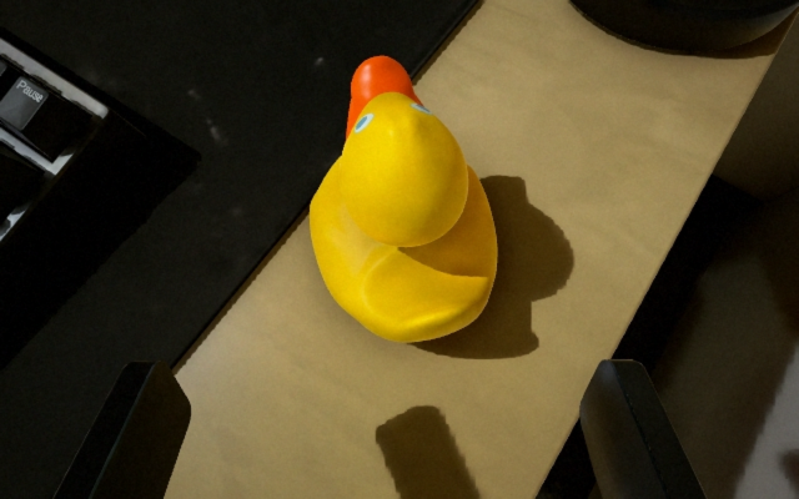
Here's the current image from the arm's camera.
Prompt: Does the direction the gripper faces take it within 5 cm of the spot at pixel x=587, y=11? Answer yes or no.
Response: no

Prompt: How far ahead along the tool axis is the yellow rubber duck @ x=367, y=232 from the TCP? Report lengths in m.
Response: 0.028 m

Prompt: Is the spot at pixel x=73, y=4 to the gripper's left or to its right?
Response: left

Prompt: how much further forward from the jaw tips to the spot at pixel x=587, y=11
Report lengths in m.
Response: 0.145 m

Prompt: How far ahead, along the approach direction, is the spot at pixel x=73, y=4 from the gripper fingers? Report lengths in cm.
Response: 15.7 cm

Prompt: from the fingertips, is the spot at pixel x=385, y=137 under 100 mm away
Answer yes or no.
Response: yes

